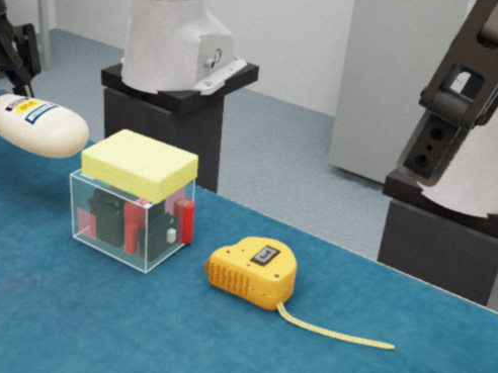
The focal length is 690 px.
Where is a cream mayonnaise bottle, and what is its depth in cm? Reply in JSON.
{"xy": [45, 123], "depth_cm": 73.4}
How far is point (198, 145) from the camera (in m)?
1.135
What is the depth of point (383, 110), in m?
2.162
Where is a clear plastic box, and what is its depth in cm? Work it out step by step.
Pixel: (117, 225)
Edges: (72, 216), (193, 228)
Apparent size = √((193 - 72)² + (228 - 216)²) = 122 px
True size ≈ 12.9 cm
Distance = focal length · true size / apparent size = 690 · 12.9 / 122 = 73.0 cm
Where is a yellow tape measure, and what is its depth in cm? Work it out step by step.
Pixel: (266, 274)
Edges: (217, 249), (293, 285)
Apparent size = √((293 - 217)² + (285 - 249)²) = 84 px
True size ≈ 8.0 cm
Distance = focal length · true size / apparent size = 690 · 8.0 / 84 = 65.7 cm
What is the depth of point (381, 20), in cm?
205.7
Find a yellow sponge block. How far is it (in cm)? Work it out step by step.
Pixel: (144, 163)
Edges: (88, 147), (187, 183)
Apparent size = √((187 - 88)² + (183 - 147)²) = 105 px
True size ≈ 10.7 cm
Distance = focal length · true size / apparent size = 690 · 10.7 / 105 = 70.3 cm
